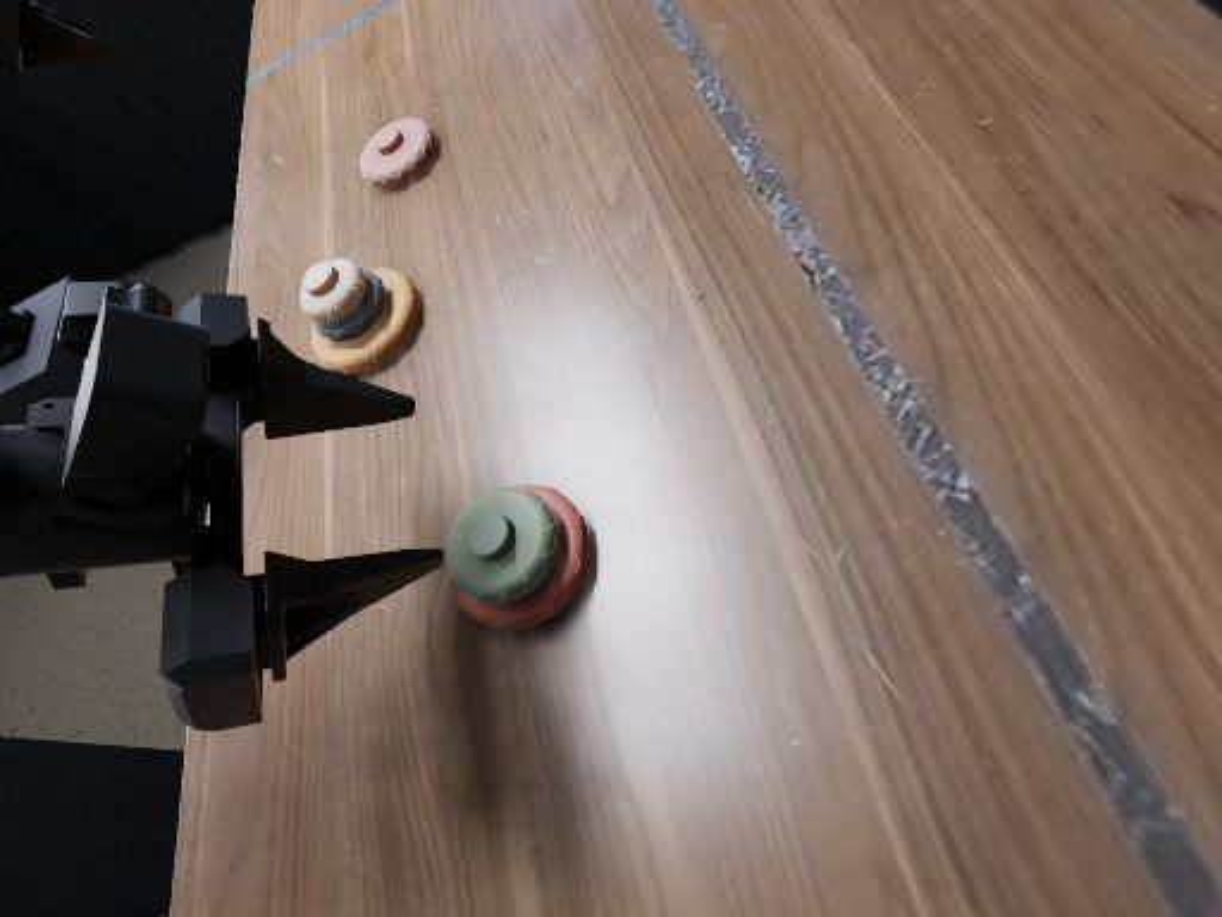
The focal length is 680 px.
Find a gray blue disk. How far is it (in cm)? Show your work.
Position in the image: (371, 314)
Endpoints: (327, 339), (384, 282)
Span in pixels = sqrt((384 - 327)^2 + (339 - 282)^2) = 81 px
Physical span ≈ 6.0 cm
Distance = focal length * physical span / span in pixels = 680 * 6.0 / 81 = 50.4 cm
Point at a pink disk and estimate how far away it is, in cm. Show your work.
Position in the image: (383, 165)
Endpoints: (363, 176), (431, 130)
Span in pixels = sqrt((431 - 363)^2 + (176 - 130)^2) = 82 px
Physical span ≈ 7.4 cm
Distance = focal length * physical span / span in pixels = 680 * 7.4 / 82 = 61.4 cm
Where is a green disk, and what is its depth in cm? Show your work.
Position in the image: (497, 564)
Endpoints: (503, 487), (503, 604)
Span in pixels = 604 - 487 = 117 px
Physical span ≈ 6.6 cm
Distance = focal length * physical span / span in pixels = 680 * 6.6 / 117 = 38.4 cm
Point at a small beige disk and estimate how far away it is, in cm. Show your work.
Position in the image: (318, 302)
Endpoints: (300, 291), (365, 291)
Span in pixels = 365 - 300 = 65 px
Physical span ≈ 5.0 cm
Distance = focal length * physical span / span in pixels = 680 * 5.0 / 65 = 52.3 cm
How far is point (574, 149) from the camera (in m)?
0.553
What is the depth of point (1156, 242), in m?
0.354
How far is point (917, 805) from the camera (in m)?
0.287
